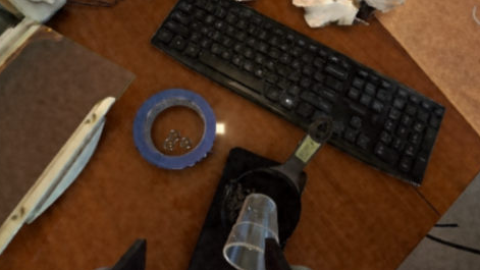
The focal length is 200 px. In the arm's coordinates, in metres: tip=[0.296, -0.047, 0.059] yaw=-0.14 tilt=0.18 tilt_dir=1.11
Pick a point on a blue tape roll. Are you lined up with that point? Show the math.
Blue tape roll: at (177, 161)
Spot straight below the gripper: (207, 216)
Gap right in the picture ≈ -0.038 m
Gap up in the picture ≈ 0.064 m
Picture right, in the arm's axes = (cos(yaw), sin(yaw)) = (cos(-0.14), sin(-0.14)) = (0.990, -0.140)
Picture up, in the arm's axes = (-sin(yaw), cos(yaw)) = (0.140, 0.990)
Move = gap right · picture right + gap up · picture up = -0.038 · (0.990, -0.140) + 0.064 · (0.140, 0.990) = (-0.029, 0.069) m
Goal = tip + move = (0.296, -0.047) + (-0.029, 0.069) = (0.267, 0.022) m
Distance to move = √((-0.029)² + 0.069²) = 0.075 m
Lined up (within 0.02 m)? 0.075 ≥ 0.02, so no
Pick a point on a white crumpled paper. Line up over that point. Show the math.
White crumpled paper: at (330, 10)
Spot straight below the gripper: (207, 216)
Gap right in the picture ≈ 0.199 m
Gap up in the picture ≈ 0.310 m
Picture right, in the arm's axes = (cos(yaw), sin(yaw)) = (cos(-0.14), sin(-0.14)) = (0.990, -0.140)
Picture up, in the arm's axes = (-sin(yaw), cos(yaw)) = (0.140, 0.990)
Move = gap right · picture right + gap up · picture up = 0.199 · (0.990, -0.140) + 0.310 · (0.140, 0.990) = (0.240, 0.279) m
Goal = tip + move = (0.296, -0.047) + (0.240, 0.279) = (0.536, 0.232) m
Distance to move = √(0.240² + 0.279²) = 0.368 m
Lined up to begin with (within 0.02 m)? 0.368 ≥ 0.02, so no
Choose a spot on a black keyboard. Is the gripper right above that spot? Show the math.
Black keyboard: at (224, 31)
Spot straight below the gripper: (207, 216)
Gap right in the picture ≈ 0.023 m
Gap up in the picture ≈ 0.266 m
Picture right, in the arm's axes = (cos(yaw), sin(yaw)) = (cos(-0.14), sin(-0.14)) = (0.990, -0.140)
Picture up, in the arm's axes = (-sin(yaw), cos(yaw)) = (0.140, 0.990)
Move = gap right · picture right + gap up · picture up = 0.023 · (0.990, -0.140) + 0.266 · (0.140, 0.990) = (0.060, 0.260) m
Goal = tip + move = (0.296, -0.047) + (0.060, 0.260) = (0.356, 0.213) m
Distance to move = √(0.060² + 0.260²) = 0.267 m
Lined up (within 0.02 m)? 0.267 ≥ 0.02, so no
